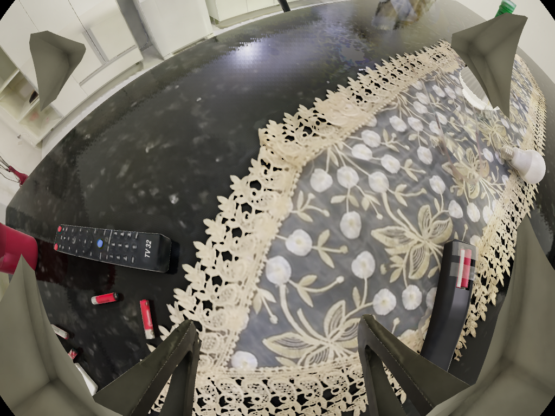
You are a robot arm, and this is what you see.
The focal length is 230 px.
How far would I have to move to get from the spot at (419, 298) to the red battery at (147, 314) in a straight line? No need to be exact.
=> 29 cm
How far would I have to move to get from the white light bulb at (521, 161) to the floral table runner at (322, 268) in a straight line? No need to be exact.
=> 38 cm
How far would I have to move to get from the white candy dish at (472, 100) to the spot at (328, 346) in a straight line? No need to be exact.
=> 49 cm
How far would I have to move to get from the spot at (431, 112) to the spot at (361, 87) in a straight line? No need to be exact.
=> 12 cm
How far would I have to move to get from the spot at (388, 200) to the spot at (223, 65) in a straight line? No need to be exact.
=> 34 cm
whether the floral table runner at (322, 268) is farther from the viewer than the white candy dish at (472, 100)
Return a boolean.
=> False
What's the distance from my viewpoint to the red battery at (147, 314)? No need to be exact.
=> 20 cm
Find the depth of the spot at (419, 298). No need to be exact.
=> 20 cm
